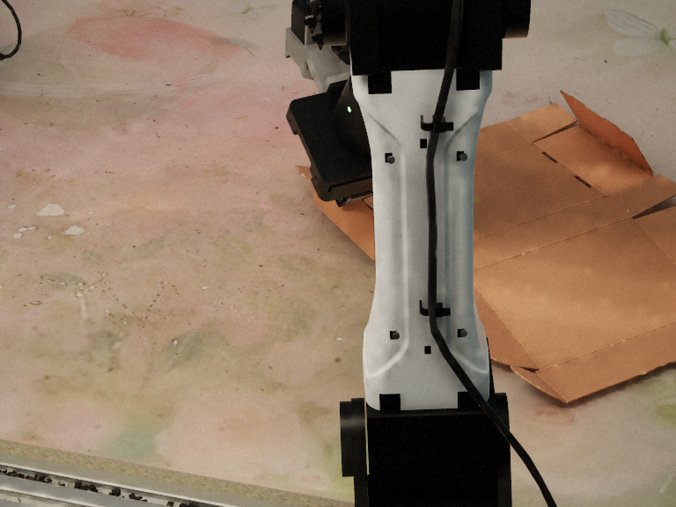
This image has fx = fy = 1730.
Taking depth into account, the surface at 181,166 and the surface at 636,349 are 41 cm apart.
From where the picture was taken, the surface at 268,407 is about 112 cm away.
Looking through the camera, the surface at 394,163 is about 79 cm away.
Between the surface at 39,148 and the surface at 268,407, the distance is 38 cm.
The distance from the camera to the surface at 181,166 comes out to 135 cm.
